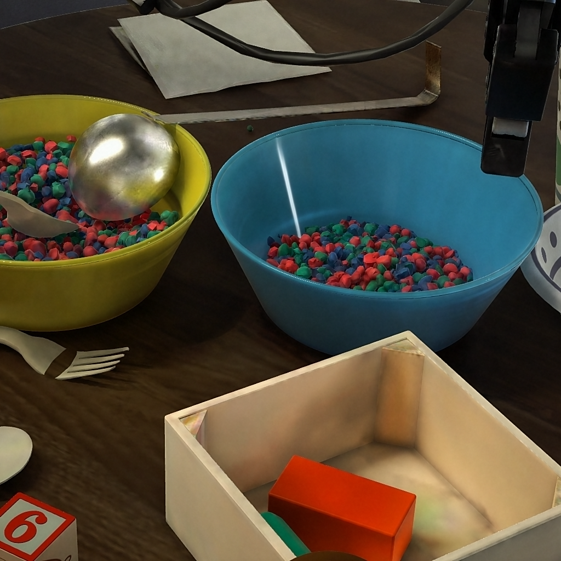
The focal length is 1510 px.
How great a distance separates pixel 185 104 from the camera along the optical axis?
3.332 feet

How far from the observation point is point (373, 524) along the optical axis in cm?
64.4

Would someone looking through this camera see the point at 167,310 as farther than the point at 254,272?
Yes

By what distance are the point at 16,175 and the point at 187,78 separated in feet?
0.711

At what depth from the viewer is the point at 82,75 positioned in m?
1.044

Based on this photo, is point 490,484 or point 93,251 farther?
point 93,251

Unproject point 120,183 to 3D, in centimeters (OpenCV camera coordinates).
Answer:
(-8.7, -5.2, 81.9)

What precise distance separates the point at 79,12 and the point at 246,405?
21.36 inches

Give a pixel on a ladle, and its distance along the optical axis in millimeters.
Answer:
(105,189), 821 millimeters

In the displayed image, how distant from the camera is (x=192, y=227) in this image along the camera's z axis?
89.1 cm

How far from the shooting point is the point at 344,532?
650mm

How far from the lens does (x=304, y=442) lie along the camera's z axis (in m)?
0.703

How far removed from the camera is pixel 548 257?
0.828 meters

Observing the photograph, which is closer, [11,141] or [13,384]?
[13,384]

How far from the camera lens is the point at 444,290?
2.389 ft

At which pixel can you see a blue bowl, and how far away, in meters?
(332,319), 0.750 meters

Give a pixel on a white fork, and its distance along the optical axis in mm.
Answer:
(46, 349), 784 mm

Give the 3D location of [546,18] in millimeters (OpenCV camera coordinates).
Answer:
(118, -117, 672)

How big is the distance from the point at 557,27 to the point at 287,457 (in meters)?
0.234

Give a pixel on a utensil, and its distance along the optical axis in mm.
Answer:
(40, 226), 820 mm

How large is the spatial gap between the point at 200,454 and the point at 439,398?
12.6 cm
